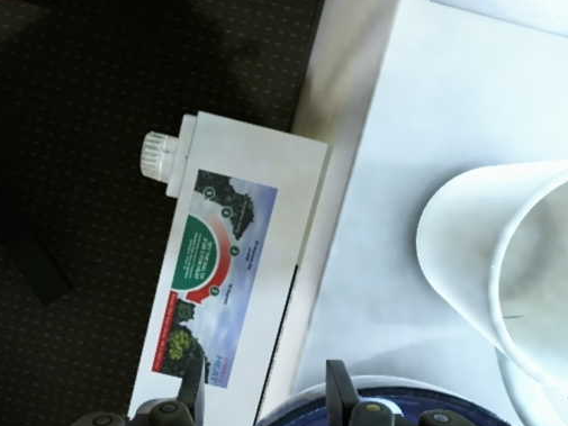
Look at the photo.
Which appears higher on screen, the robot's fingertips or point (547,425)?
the robot's fingertips
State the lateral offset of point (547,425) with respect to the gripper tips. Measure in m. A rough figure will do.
0.13m to the right
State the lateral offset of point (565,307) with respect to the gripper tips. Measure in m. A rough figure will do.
0.15m to the right
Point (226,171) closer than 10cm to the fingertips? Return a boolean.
false
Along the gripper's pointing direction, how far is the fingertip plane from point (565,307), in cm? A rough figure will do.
about 5cm
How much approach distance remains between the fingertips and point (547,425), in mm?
about 26mm
